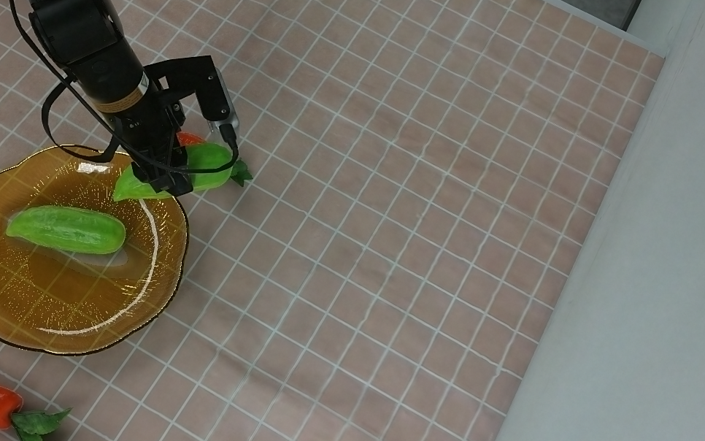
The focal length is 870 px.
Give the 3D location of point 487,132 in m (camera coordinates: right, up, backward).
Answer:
(0.173, 0.112, -1.113)

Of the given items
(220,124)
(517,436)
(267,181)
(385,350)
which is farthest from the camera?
(267,181)

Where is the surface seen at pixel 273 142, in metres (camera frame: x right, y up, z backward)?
(-0.097, 0.096, -1.064)

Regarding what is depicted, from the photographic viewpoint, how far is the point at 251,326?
958mm

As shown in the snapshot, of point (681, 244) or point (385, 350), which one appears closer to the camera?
point (681, 244)

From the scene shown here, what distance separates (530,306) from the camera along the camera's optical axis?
1015 mm

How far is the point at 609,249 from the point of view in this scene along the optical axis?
0.885 metres

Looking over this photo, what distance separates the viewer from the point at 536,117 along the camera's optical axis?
3.716ft

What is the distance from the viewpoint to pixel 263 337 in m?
0.955

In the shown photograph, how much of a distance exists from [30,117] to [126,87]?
1.078 feet

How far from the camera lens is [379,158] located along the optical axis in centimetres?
107.4

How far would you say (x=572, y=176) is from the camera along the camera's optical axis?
1101mm

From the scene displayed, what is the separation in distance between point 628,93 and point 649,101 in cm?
3.4

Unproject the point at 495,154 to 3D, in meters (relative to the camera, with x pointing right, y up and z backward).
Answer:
(0.180, 0.083, -1.100)

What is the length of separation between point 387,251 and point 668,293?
0.455m

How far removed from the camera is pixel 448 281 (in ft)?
3.330

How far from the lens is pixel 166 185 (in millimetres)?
814

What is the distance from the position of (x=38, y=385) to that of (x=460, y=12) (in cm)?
72.3

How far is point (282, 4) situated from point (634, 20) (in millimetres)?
1187

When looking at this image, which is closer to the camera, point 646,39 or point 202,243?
point 202,243

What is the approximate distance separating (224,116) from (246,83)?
31.7 cm

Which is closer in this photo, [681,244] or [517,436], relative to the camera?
[681,244]

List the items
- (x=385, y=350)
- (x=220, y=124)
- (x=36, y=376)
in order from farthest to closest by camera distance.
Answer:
(x=385, y=350)
(x=36, y=376)
(x=220, y=124)
